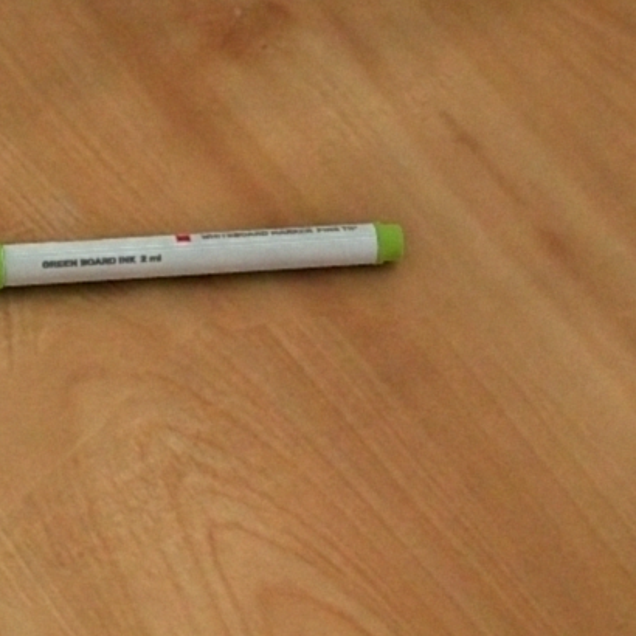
[request] distance camera the surface at (x=186, y=264)
Report lengths in cm. Format: JSON
[reply] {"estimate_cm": 50.9}
[request] Range to the surface at (x=500, y=421) in cm? Format: JSON
[reply] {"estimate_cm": 50.4}
[request] Tell me how far it is between the surface at (x=211, y=318) and the surface at (x=540, y=292). Report lengths in cm. Format: JSON
[reply] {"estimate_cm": 8.4}
[request] does the surface at (x=211, y=318) sit closer to the lens than the surface at (x=618, y=28) does
Format: JSON
[reply] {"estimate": true}
[request] Find the depth of the surface at (x=540, y=134). Report lengths in cm. Format: JSON
[reply] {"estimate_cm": 56.0}
